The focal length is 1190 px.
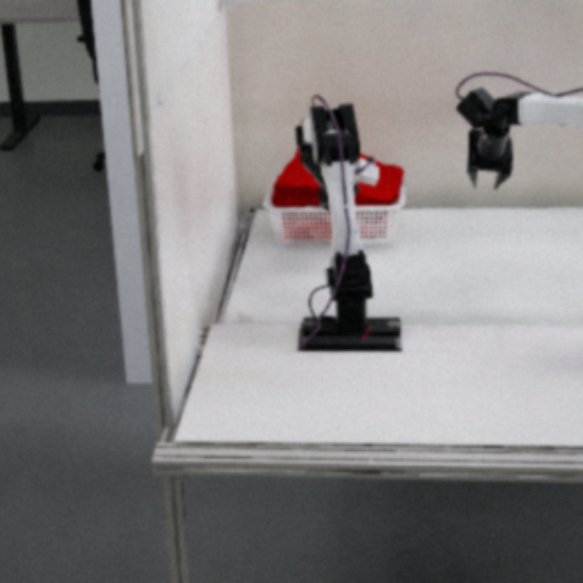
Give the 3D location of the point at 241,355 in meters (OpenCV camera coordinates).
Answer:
(-0.101, 0.129, 2.404)

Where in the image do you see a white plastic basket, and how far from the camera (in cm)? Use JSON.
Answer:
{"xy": [281, 239], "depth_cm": 293.4}

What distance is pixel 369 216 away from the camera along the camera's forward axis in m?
2.875

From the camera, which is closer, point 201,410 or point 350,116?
point 201,410

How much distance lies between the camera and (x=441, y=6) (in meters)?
2.958

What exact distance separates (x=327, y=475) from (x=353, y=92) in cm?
129.8

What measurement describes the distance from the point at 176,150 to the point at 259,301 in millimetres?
490

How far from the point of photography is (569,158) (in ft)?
10.206

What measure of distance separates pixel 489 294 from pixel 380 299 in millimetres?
237

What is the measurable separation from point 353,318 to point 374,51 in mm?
881

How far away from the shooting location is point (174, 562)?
2.173 meters

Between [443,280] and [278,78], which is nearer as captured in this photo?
[443,280]

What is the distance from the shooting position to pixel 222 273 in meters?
2.889

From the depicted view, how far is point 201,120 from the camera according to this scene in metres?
2.593

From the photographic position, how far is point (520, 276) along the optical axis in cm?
272.9

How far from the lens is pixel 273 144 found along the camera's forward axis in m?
3.128

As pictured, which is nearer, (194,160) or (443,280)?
(194,160)

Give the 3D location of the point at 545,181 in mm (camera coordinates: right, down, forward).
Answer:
(656, -285, 3140)
